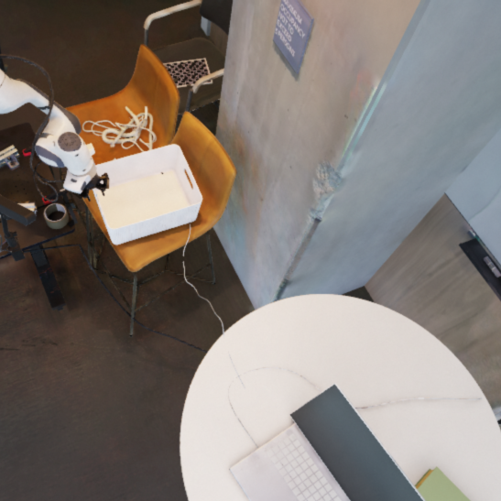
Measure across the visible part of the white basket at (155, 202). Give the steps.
Actual span ≈ 40.7 cm
Edge pixels: (98, 207), (193, 178)
Span in pixels = √((193 - 98)² + (207 - 178)²) = 99 px
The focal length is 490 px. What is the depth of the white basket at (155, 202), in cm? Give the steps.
Depth = focal length · actual span / span in pixels = 490 · 40.7 / 99 = 201.4 cm
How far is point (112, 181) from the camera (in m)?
2.026
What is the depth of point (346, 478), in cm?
123.7
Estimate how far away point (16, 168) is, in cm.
202.4
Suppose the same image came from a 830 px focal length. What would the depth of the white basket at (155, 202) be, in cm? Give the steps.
Depth = focal length · actual span / span in pixels = 830 · 40.7 / 99 = 341.2 cm
